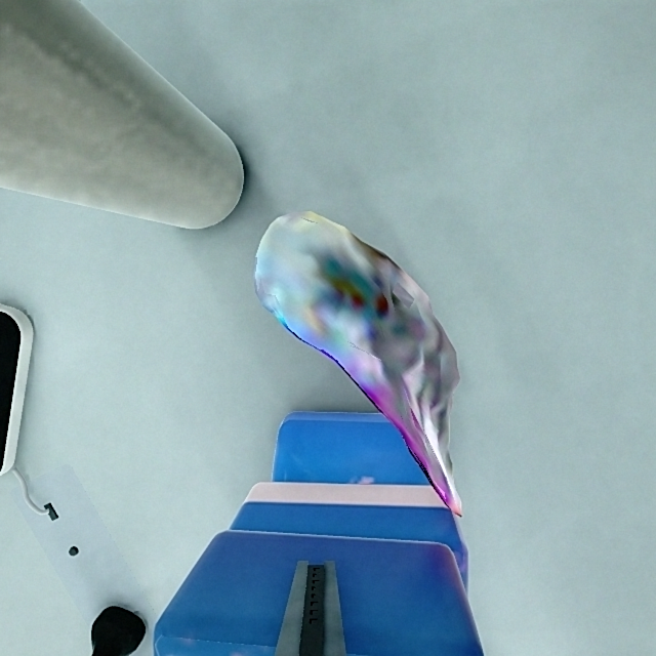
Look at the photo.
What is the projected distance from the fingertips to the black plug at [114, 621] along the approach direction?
It's 7 inches.

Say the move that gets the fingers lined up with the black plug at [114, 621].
6 inches left and 4 inches down should do it.

